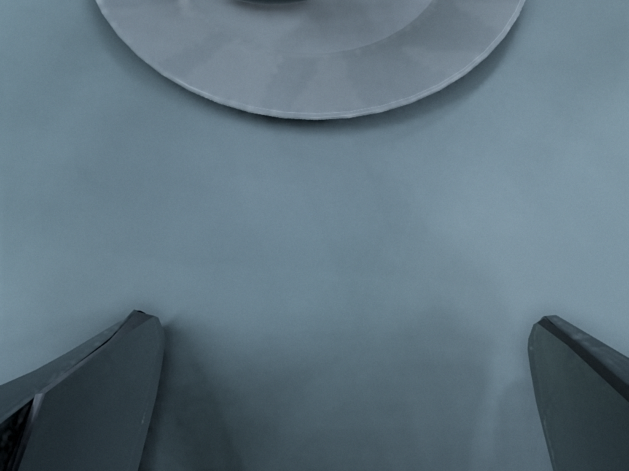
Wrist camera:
How far off is point (x=214, y=154) from whoever took this picture (centimeters)? Return JSON.
Answer: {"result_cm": 17.5}
Estimate how far from the lens point (x=604, y=206) is. Measure in centimeters. Return JSON.
Answer: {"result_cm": 17.4}
Estimate the camera's range to point (x=607, y=23). Measure in centimeters. Return JSON.
Answer: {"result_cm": 19.5}
Now find how far point (x=455, y=125) is from point (x=53, y=97). Measure in centimeters. Return JSON.
Answer: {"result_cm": 11.2}
